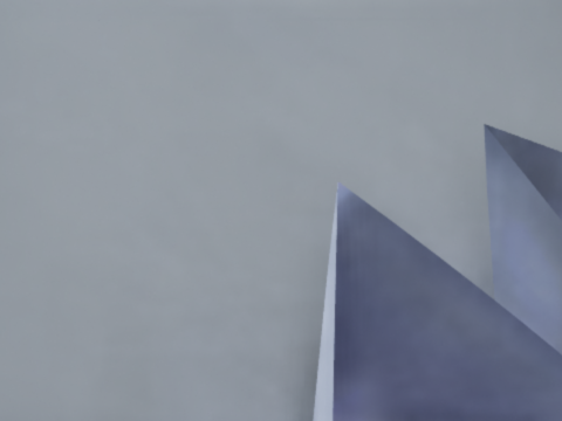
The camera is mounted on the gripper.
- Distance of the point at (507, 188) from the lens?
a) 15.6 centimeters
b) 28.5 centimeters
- a
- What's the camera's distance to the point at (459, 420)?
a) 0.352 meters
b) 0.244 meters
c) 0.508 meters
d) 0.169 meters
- d
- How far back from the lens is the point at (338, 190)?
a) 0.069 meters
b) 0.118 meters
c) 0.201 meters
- b
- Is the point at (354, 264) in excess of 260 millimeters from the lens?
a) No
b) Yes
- a
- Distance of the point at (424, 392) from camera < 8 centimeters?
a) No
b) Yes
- a
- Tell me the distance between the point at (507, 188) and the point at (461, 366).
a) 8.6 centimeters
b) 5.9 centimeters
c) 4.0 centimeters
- c
